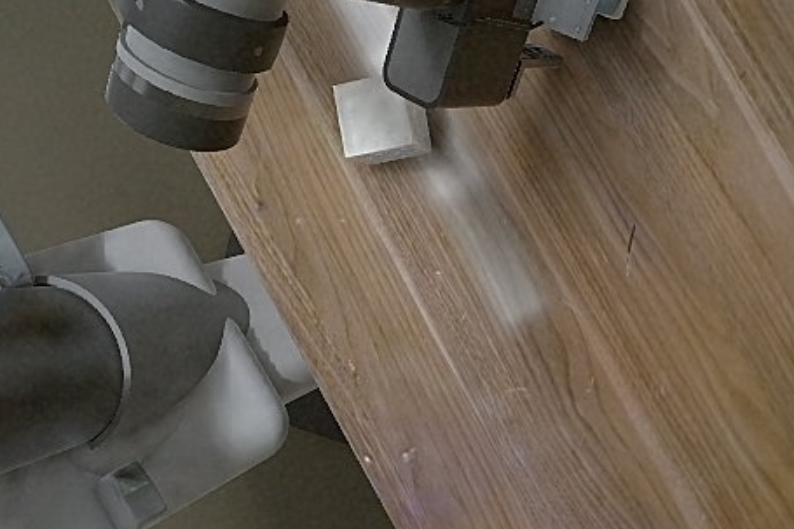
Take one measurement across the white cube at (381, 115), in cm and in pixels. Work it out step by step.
Real size ≈ 6.6 cm
Endpoints: (375, 76), (389, 160)
Size in the image = √((389 - 375)² + (160 - 76)²) = 85 px
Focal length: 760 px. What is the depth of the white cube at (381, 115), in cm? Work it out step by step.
Distance from the camera = focal length · real size / size in the image = 760 · 6.6 / 85 = 59.0 cm
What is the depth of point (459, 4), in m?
0.407
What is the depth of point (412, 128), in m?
0.555
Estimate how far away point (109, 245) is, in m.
0.843
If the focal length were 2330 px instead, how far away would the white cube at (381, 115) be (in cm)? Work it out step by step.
Distance from the camera = focal length · real size / size in the image = 2330 · 6.6 / 85 = 180.9 cm
